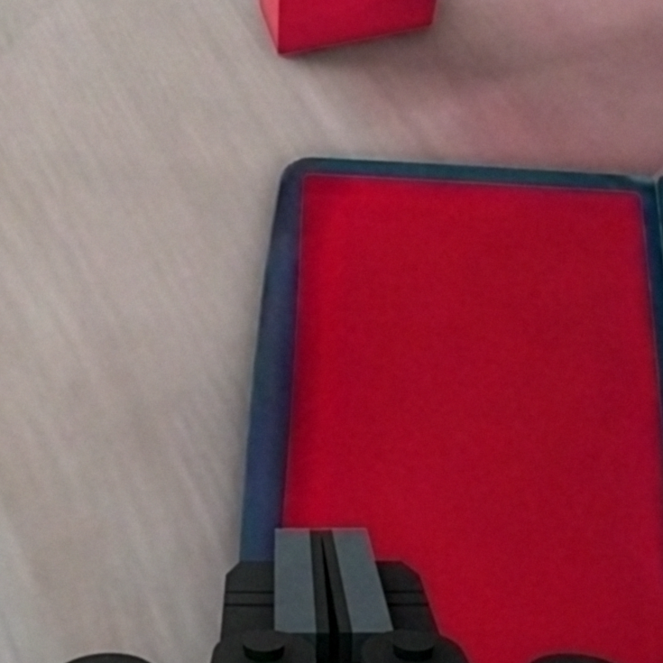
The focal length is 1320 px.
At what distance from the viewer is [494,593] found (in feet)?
0.764

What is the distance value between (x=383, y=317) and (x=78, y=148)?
8.1 cm

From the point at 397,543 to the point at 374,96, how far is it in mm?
112

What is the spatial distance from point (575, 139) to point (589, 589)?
10.9 centimetres

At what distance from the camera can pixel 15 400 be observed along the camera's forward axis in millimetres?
257

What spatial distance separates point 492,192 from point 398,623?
0.424 ft

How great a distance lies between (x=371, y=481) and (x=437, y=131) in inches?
3.61

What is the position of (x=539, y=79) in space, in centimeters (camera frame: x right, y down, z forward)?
(4.7, -5.7, 30.7)

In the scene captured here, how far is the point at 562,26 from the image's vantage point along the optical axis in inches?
12.42

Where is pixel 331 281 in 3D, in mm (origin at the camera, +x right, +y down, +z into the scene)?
(0, -10, 266)

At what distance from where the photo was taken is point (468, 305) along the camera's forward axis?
26.4 cm

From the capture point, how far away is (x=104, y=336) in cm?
26.5

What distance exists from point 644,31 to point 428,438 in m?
0.125

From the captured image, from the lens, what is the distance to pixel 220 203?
11.19 inches

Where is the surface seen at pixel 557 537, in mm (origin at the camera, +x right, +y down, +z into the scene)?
(41, 37, 239)

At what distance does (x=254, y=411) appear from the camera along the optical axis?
0.822 feet

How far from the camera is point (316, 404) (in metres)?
0.251

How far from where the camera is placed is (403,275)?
267 mm
